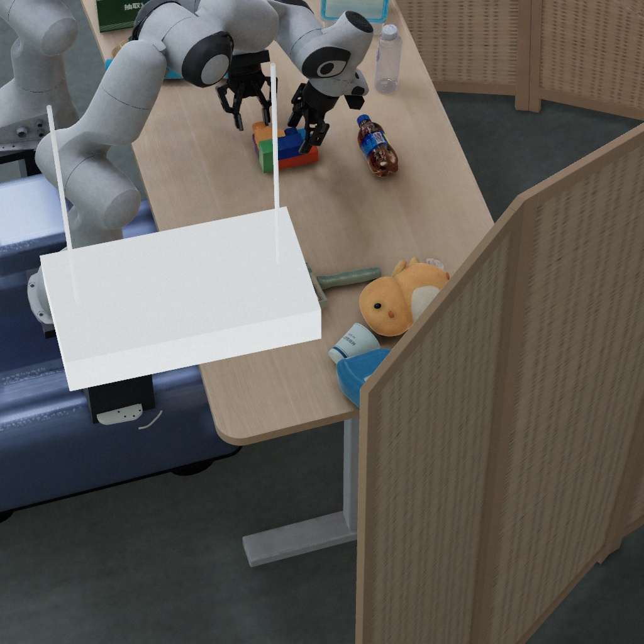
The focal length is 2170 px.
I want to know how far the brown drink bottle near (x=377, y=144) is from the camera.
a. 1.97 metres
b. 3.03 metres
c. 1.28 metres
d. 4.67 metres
d.
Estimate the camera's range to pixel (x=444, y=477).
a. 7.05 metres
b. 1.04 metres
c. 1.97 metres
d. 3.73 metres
d.
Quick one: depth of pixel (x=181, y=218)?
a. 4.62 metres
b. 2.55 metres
a.
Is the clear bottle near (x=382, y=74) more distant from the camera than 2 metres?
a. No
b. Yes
b.
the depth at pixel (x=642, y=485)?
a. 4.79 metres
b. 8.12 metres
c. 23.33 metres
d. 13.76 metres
a.
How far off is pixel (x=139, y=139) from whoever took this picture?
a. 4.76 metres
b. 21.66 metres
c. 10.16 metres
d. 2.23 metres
a.
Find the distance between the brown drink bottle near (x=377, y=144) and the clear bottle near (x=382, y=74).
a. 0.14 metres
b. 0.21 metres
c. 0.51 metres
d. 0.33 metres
b.
